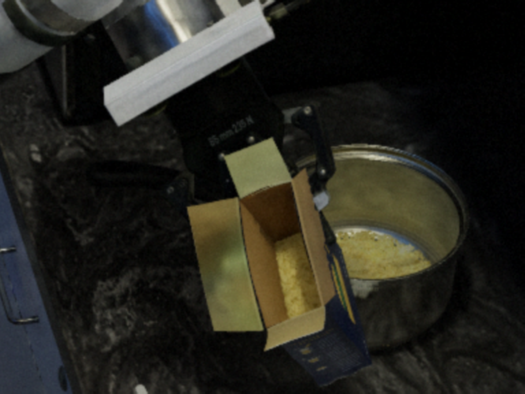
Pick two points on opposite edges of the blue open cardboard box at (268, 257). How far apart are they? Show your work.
Actual size: about 16.2 cm
Edges: (240, 150), (297, 362)
Size in the image = sqrt((297 - 240)^2 + (362 - 150)^2) = 220 px
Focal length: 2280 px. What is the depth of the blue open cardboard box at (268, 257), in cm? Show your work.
Depth = focal length * actual size / size in the image = 2280 * 16.2 / 220 = 167.9 cm
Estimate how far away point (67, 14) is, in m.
1.644
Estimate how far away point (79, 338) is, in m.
1.960
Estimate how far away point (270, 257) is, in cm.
173.6
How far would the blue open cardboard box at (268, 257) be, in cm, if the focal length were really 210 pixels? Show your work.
Depth = focal length * actual size / size in the image = 210 * 16.2 / 220 = 15.5 cm
